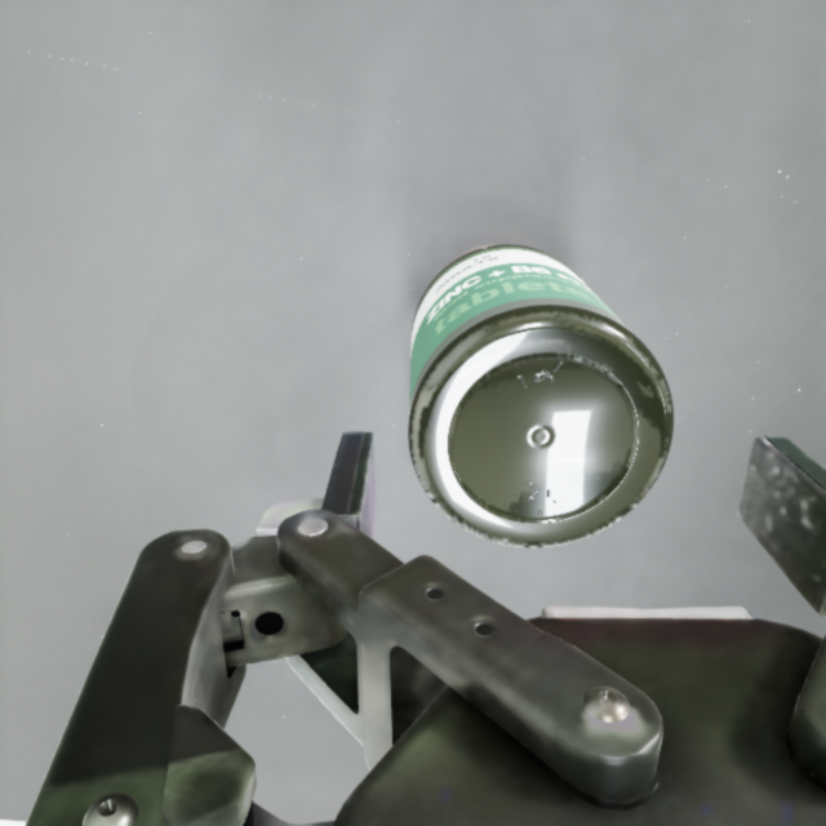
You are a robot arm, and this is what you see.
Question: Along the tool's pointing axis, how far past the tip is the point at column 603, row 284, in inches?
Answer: 4.3 in

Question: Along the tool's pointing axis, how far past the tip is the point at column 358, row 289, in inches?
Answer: 4.3 in

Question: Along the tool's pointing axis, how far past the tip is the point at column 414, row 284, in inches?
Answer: 4.3 in

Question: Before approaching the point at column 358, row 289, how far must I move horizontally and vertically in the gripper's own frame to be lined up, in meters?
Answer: left: 0.055 m / up: 0.013 m

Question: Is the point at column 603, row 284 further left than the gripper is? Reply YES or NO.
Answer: NO

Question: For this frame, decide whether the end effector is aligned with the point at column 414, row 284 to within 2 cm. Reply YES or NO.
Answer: NO

